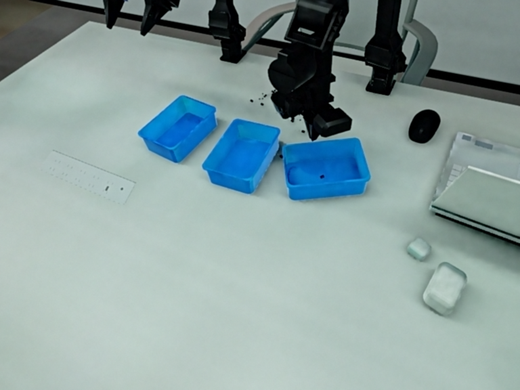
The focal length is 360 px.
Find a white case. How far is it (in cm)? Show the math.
Pixel: (441, 282)
Endpoints: (434, 309), (456, 267)
Span in the image = √((456 − 434)² + (309 − 267)²) = 47 px
Physical span ≈ 7.7 cm
Distance from the camera = focal length × physical span ÷ span in the image = 360 × 7.7 ÷ 47 = 59.0 cm
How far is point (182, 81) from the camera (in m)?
1.087
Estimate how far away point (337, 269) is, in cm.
67.2
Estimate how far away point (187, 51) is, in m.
1.187
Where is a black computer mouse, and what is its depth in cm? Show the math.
Pixel: (425, 131)
Endpoints: (416, 142), (432, 109)
Span in the image = √((432 − 416)² + (142 − 109)²) = 37 px
Physical span ≈ 9.0 cm
Distance from the camera = focal length × physical span ÷ span in the image = 360 × 9.0 ÷ 37 = 87.6 cm
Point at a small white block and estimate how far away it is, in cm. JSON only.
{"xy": [422, 248], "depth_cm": 65.2}
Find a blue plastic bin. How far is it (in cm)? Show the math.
Pixel: (231, 171)
Endpoints: (218, 140), (267, 168)
Span in the image = √((267 − 218)² + (168 − 140)²) = 56 px
Physical span ≈ 12.8 cm
Distance from the camera = focal length × physical span ÷ span in the image = 360 × 12.8 ÷ 56 = 82.3 cm
